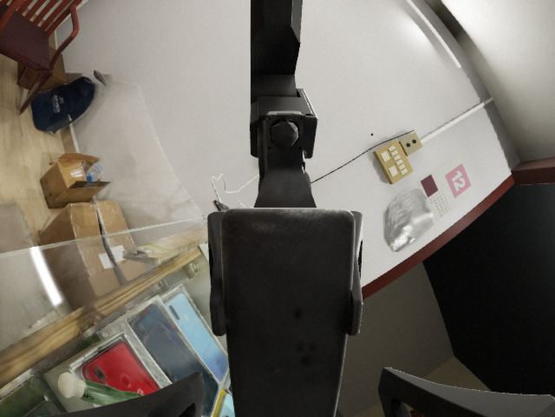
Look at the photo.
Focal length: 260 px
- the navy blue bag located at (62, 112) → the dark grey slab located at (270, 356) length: 189.6 cm.
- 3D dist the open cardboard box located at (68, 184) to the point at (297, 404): 141.8 cm.
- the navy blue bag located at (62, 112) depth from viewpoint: 117.5 cm.
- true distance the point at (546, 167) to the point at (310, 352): 179.0 cm.
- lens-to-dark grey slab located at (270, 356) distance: 8.8 cm.
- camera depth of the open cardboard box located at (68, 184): 99.8 cm.
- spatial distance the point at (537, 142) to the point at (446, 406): 193.5 cm.
